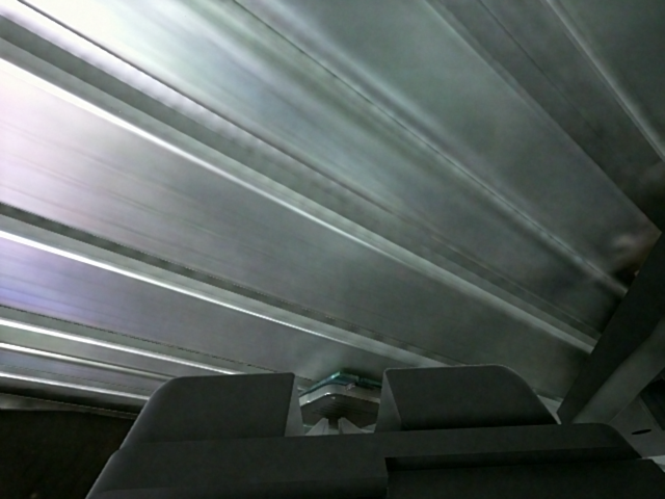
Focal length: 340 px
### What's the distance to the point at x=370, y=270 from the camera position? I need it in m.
0.084 m.

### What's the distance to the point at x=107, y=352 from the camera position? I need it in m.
0.108 m.

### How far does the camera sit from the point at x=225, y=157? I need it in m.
0.063 m.

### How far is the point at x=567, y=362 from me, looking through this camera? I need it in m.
0.128 m.

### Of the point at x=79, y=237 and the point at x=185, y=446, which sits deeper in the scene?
The point at x=79, y=237.

